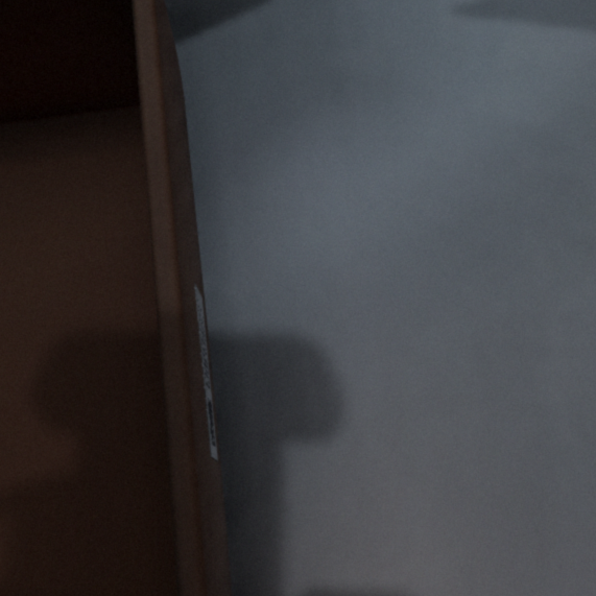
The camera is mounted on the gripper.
The real-world distance between point [339, 76] and point [375, 382] is approximately 98 mm.
Looking through the camera, point [114, 52] is about 213 mm away.
The distance of point [114, 52] from point [181, 436] is about 120 mm.
Point [181, 436] sits 148 mm from the camera.
From the lens, point [132, 419] is about 209 mm away.
